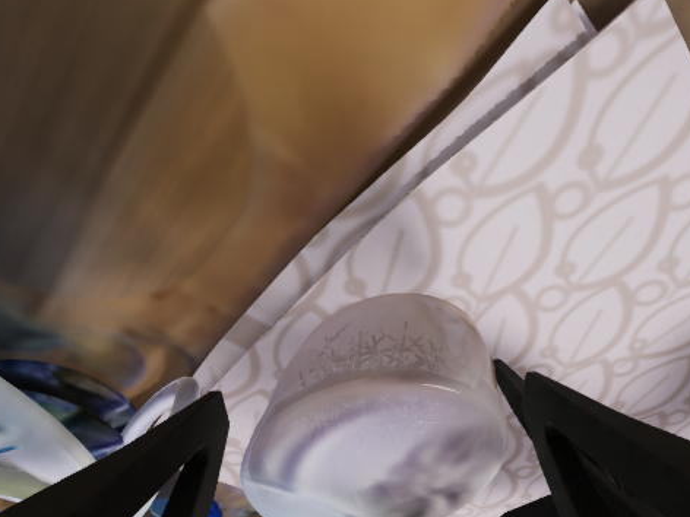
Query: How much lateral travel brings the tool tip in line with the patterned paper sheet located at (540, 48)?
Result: Right by 4.8cm
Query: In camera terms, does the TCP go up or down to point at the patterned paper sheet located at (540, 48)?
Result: Up
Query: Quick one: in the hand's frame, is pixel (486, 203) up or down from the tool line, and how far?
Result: Up by 5.0cm
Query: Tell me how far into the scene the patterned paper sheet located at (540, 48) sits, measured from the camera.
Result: 10.8cm
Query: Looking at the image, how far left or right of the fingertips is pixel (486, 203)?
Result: Right by 3.9cm
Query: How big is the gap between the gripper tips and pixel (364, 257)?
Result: 4.9cm
